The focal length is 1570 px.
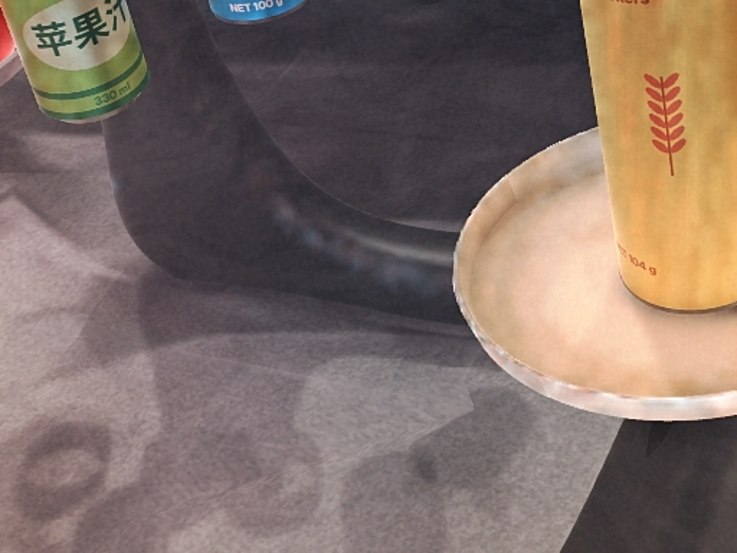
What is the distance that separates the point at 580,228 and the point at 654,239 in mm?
83

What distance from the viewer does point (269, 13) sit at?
94.7 cm

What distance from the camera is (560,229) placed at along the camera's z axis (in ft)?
2.39

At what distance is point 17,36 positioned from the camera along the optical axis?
0.87 m

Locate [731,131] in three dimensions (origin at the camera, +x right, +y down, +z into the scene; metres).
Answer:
(0.141, -0.056, 0.610)

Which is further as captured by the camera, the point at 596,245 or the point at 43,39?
the point at 43,39

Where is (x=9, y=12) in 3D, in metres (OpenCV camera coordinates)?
(-0.196, -0.144, 0.857)

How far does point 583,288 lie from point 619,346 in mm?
43

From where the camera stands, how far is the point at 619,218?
65.7cm

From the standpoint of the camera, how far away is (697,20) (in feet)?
1.89

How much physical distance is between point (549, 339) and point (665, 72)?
135 millimetres

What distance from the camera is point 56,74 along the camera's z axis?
87.1cm

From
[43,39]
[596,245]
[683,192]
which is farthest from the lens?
[43,39]

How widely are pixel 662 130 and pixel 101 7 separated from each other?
37.3 cm

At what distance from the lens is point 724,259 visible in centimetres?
64.6

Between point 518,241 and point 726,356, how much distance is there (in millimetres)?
123

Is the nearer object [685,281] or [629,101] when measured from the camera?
[629,101]

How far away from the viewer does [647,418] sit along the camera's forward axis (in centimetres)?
61.0

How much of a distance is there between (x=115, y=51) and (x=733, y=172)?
15.40 inches

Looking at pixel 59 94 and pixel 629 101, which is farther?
pixel 59 94

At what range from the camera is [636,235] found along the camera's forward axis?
651 mm

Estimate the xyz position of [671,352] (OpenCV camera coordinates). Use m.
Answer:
(0.125, 0.031, 0.649)

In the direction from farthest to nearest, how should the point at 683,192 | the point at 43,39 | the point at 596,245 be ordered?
the point at 43,39, the point at 596,245, the point at 683,192
